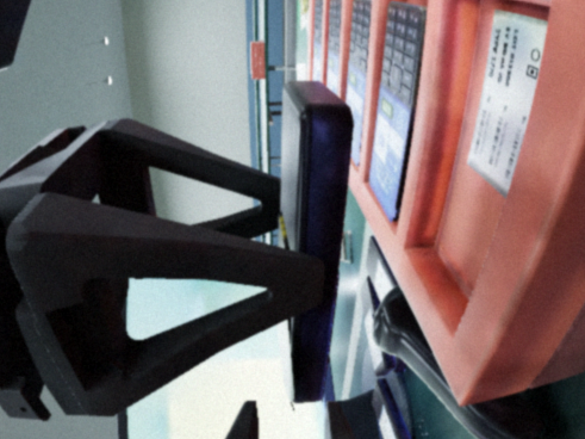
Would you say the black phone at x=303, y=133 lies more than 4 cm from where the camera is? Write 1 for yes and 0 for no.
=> 1
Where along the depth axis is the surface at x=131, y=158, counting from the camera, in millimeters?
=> Depth: 136 mm.
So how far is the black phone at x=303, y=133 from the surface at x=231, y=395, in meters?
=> About 0.411 m apart.
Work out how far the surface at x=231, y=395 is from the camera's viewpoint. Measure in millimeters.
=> Around 426 mm.
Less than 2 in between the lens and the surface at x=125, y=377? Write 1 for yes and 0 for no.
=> 0
